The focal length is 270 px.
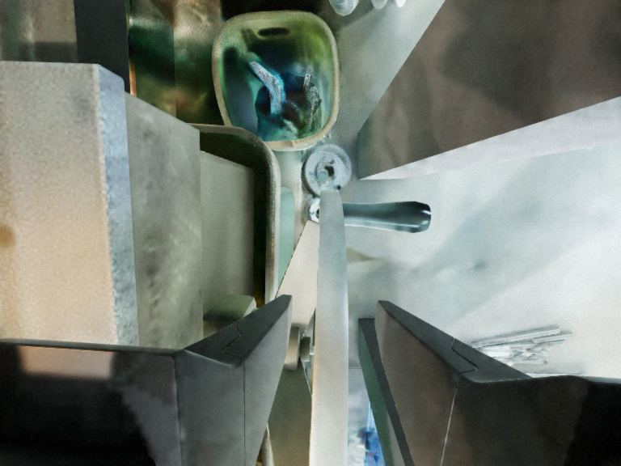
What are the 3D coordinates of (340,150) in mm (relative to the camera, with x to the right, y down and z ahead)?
(94, -254, 822)

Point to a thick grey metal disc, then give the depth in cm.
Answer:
(319,160), 76.3 cm

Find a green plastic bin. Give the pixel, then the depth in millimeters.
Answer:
(261, 94), 694 millimeters

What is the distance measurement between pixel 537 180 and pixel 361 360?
2.576 feet

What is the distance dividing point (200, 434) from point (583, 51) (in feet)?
0.655

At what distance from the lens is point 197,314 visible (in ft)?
0.570

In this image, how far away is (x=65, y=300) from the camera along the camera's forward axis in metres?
0.101

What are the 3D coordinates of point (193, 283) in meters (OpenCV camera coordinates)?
(-0.073, 0.032, 0.166)

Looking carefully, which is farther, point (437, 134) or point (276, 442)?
point (437, 134)

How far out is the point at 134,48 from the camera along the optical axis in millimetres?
628

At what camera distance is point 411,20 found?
762 millimetres

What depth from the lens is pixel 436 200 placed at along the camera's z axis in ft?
2.747

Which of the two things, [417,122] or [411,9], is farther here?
[411,9]

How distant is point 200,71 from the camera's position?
80.0 cm

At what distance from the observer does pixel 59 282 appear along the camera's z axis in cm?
10.0

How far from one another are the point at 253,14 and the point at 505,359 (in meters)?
1.220

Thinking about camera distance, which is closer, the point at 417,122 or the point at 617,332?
the point at 417,122

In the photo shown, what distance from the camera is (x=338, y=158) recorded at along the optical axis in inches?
30.02

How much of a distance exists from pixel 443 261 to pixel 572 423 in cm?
93.0
